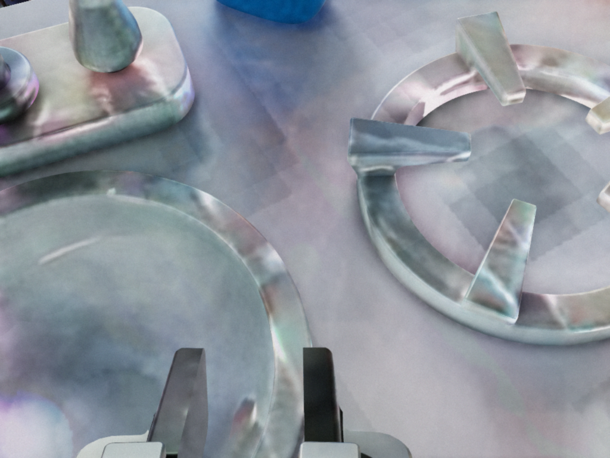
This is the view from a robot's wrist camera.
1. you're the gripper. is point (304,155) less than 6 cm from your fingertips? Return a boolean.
false
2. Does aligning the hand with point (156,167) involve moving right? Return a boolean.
false
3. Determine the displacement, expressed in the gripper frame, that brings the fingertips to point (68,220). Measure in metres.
The TCP reaches point (68,220) after a tool-frame translation of 0.085 m left, 0.014 m down and 0.136 m forward.
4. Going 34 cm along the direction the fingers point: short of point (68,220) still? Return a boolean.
false
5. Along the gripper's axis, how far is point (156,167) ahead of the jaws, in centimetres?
The approach depth from the fingertips to point (156,167) is about 14.3 cm.
